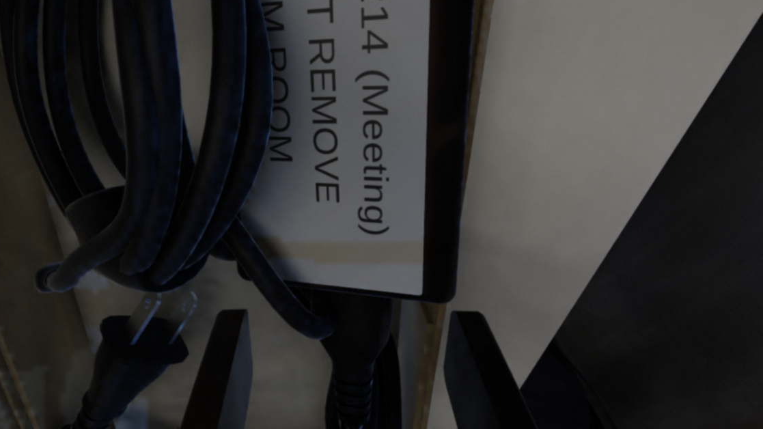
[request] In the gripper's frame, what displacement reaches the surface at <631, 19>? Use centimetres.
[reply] 8.4 centimeters to the right, 6.5 centimeters up, 5.8 centimeters forward.
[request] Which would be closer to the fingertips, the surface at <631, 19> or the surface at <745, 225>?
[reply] The surface at <631, 19>.
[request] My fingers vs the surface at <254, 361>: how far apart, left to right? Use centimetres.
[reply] 3.2 centimeters to the left.
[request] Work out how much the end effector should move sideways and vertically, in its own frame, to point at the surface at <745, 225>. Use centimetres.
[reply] 30.5 centimeters to the right, 8.4 centimeters down.
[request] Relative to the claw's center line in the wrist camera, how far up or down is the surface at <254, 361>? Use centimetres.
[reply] 5.3 centimeters down.
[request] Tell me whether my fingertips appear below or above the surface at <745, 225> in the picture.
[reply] Below.
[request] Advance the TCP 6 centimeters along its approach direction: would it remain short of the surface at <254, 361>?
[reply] No.
